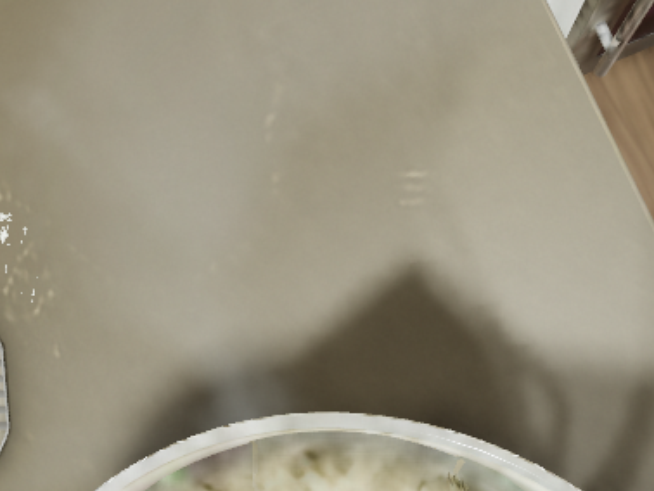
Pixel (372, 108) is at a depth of 8.8 inches.
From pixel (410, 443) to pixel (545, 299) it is 3.1 inches.
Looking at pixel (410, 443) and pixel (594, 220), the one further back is pixel (594, 220).
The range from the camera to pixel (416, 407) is 7.9 inches.
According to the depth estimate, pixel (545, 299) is 8.1 inches from the camera.
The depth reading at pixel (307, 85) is 9.0 inches.
